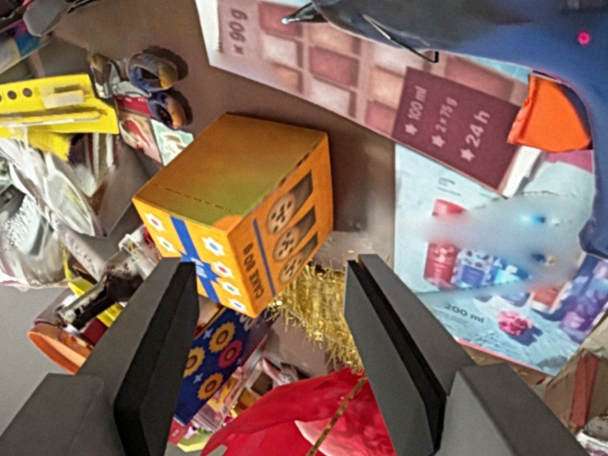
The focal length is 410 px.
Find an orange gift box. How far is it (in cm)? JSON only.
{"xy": [291, 223], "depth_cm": 26.5}
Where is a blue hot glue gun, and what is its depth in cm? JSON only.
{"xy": [546, 6], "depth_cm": 10.4}
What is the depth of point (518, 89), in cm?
16.0
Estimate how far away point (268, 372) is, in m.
0.703
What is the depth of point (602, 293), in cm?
20.3
